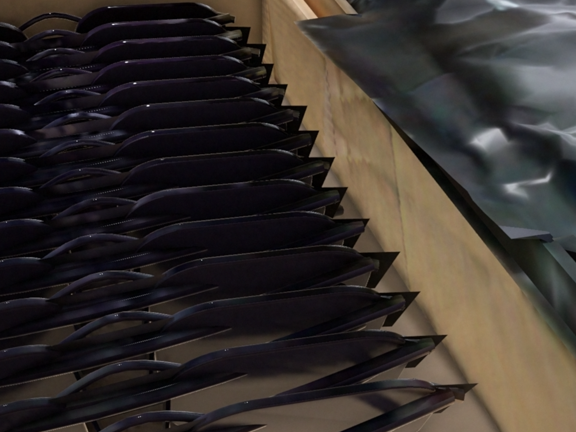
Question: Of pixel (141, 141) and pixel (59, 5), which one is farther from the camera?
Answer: pixel (59, 5)

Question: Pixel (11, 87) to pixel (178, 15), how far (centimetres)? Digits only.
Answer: 7

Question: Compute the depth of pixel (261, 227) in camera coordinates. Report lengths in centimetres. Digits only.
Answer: 18

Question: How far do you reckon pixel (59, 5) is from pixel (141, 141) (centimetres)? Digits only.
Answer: 10

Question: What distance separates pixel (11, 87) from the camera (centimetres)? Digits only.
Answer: 23

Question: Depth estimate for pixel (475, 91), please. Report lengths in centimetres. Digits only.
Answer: 20

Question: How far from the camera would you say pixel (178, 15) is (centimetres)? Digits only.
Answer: 27

